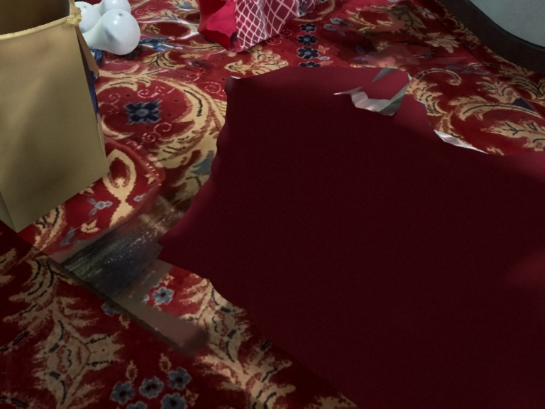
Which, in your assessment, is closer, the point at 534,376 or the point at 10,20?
the point at 534,376

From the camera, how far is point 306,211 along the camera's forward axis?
1.542ft

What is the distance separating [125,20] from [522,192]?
87.7cm

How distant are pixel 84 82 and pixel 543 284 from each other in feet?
1.974

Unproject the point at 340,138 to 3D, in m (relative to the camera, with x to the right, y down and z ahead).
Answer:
(0.048, -0.047, 0.409)

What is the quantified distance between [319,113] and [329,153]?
0.154ft

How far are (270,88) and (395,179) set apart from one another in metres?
0.107

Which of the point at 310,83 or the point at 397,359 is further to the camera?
the point at 397,359

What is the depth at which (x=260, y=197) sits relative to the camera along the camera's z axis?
49.8 centimetres

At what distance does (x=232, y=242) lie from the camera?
0.551 meters

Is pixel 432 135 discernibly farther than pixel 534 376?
No

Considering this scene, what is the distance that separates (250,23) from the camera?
1.093 meters

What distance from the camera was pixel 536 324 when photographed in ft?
1.244

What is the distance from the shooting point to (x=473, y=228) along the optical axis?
0.376 meters

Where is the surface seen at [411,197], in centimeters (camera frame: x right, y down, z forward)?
(9.7, -0.5, 39.7)

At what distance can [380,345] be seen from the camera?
0.501 meters

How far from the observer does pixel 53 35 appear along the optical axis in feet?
2.207

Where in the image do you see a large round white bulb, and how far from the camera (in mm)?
(121,35), 1037 mm
